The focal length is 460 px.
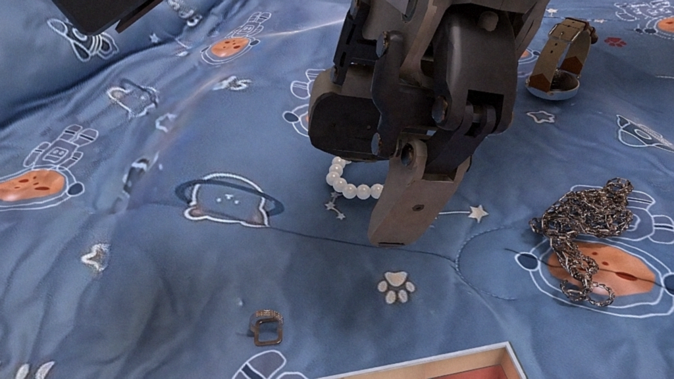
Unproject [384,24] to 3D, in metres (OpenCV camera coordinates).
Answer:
(0.017, -0.058, 0.162)

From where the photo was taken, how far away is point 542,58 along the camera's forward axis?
14.64 inches

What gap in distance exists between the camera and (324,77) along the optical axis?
21.5 cm

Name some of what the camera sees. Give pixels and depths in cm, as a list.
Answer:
- white pearl bracelet (331,177): 31.9 cm
- brown accessory (278,318): 22.9 cm
- silver chain necklace (595,201): 28.4 cm
- watch (566,87): 37.9 cm

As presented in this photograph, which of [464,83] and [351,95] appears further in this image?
[351,95]

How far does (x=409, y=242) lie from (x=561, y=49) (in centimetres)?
26.1

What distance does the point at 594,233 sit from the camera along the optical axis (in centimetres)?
26.1

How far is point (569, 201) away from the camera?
11.21 inches

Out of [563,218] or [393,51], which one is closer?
[393,51]

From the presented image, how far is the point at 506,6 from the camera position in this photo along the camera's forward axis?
0.127 metres

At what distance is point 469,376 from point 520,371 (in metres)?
0.023

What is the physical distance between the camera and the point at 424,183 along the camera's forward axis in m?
0.155

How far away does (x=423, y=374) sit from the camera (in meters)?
0.168

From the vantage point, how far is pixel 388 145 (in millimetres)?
156

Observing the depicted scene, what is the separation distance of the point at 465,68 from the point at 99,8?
0.093 m

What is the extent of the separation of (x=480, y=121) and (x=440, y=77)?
0.059 ft

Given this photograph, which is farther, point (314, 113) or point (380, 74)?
point (314, 113)

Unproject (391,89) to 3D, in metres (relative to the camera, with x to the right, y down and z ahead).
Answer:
(0.017, -0.032, 0.145)
